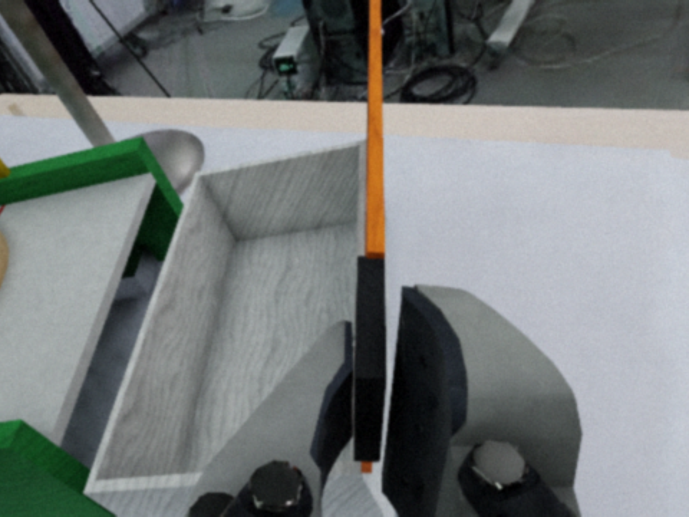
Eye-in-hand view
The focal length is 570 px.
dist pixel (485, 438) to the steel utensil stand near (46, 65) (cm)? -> 46.3 cm
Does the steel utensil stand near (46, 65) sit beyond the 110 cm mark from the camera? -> no
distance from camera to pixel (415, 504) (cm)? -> 11.6 cm
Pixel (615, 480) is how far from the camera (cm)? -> 24.7 cm
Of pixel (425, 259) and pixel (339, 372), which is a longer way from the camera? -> pixel (425, 259)
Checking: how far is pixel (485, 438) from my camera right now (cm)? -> 8.4 cm
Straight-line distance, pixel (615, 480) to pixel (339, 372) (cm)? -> 19.9 cm
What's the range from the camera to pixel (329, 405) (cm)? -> 10.2 cm
